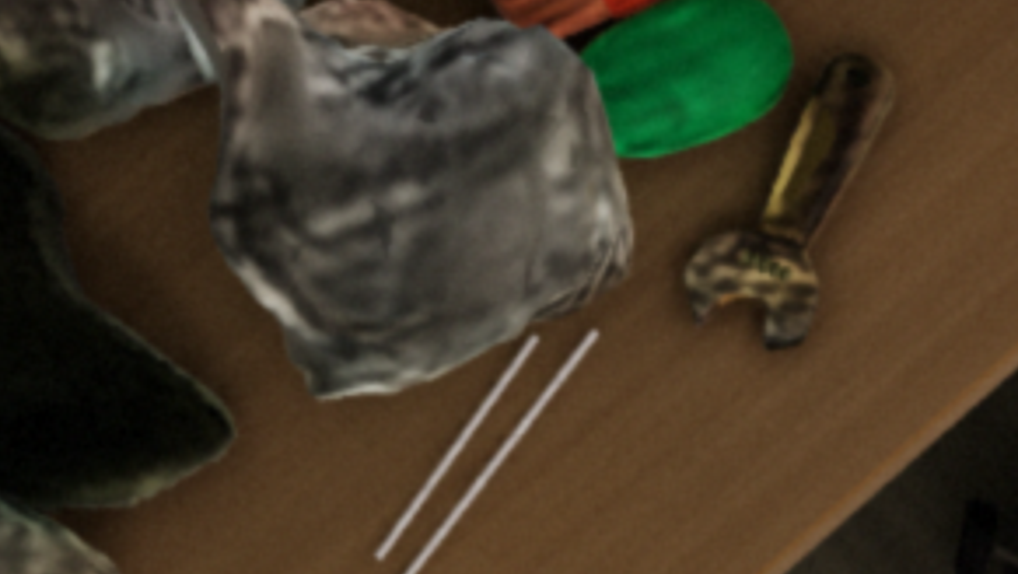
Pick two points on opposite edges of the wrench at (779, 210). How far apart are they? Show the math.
Physical size ≈ 10.3 cm
Edges: (745, 303), (836, 56)
Apparent size = √((836 - 745)² + (303 - 56)²) = 263 px
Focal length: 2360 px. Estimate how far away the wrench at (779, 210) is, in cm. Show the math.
Distance = focal length × physical size / apparent size = 2360 × 10.3 / 263 = 92.4 cm
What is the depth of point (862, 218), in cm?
89.8
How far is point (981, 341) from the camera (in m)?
0.884
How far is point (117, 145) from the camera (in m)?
0.911
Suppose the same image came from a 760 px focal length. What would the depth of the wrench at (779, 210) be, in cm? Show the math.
Distance = focal length × physical size / apparent size = 760 × 10.3 / 263 = 29.8 cm
